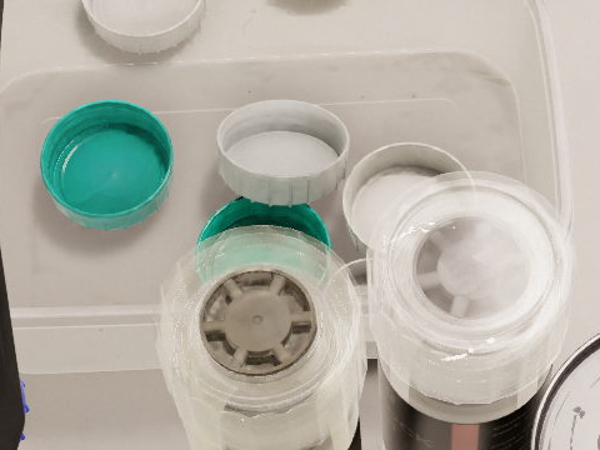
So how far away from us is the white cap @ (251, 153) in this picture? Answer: about 58.4 cm
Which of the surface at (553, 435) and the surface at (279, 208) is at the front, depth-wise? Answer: the surface at (553, 435)
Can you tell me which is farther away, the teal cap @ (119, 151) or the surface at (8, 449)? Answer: the teal cap @ (119, 151)
